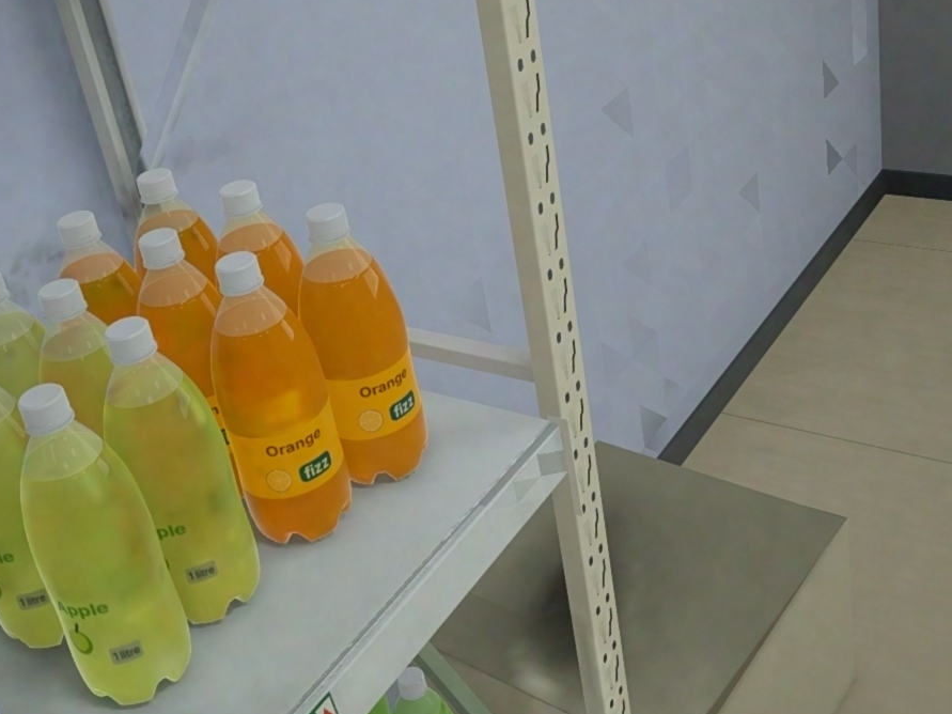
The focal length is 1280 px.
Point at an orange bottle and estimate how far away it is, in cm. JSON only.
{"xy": [296, 468], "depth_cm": 95.9}
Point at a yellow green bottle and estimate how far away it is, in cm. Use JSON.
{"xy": [118, 610], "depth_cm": 83.4}
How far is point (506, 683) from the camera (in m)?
1.705
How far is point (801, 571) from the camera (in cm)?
178.5
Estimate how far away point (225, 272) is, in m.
0.913
